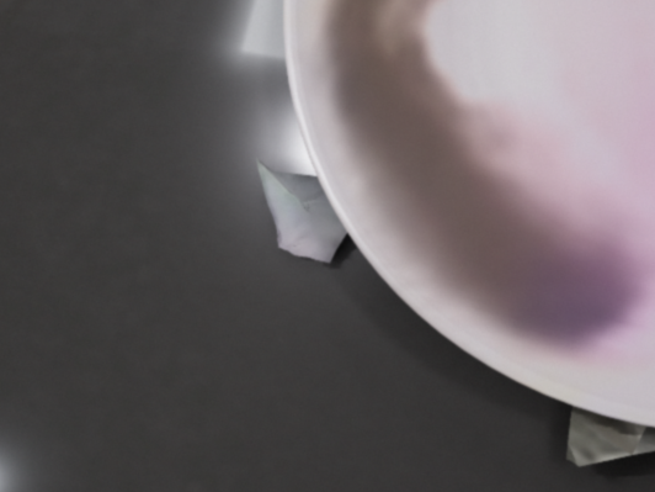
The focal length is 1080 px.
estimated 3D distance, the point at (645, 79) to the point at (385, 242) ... 0.08 m
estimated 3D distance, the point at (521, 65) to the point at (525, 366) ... 0.08 m
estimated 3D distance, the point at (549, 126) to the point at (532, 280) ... 0.04 m
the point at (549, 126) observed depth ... 0.28 m
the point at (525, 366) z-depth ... 0.24 m
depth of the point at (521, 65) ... 0.28 m
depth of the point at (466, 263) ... 0.26 m
